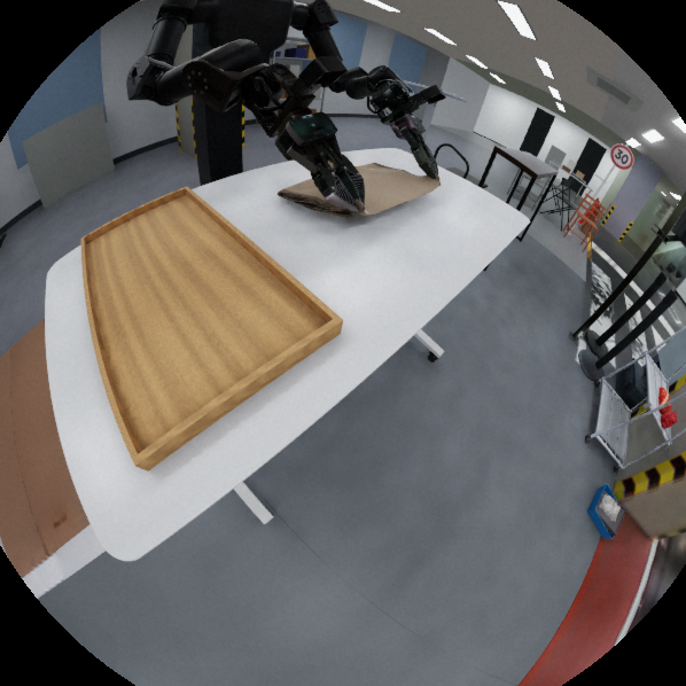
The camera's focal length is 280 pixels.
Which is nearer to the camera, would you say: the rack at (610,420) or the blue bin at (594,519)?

The blue bin

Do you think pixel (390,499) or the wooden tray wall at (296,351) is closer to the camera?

The wooden tray wall at (296,351)

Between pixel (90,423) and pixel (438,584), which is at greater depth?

Pixel (438,584)

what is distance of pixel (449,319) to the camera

About 150.0 centimetres

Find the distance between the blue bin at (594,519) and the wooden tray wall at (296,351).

About 177.7 centimetres

